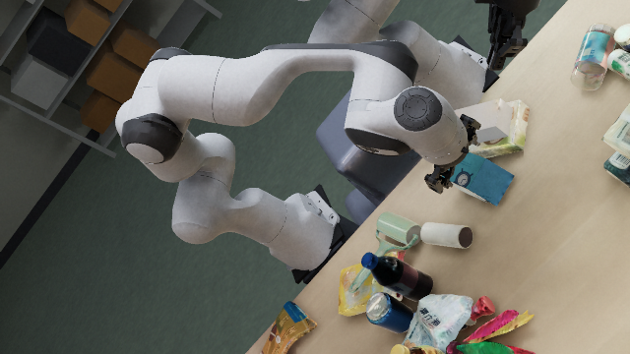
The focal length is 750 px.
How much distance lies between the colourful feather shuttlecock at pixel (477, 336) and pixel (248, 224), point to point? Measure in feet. 1.9ft
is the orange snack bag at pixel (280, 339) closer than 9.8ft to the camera Yes
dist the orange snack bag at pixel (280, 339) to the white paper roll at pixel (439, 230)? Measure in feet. 1.6ft
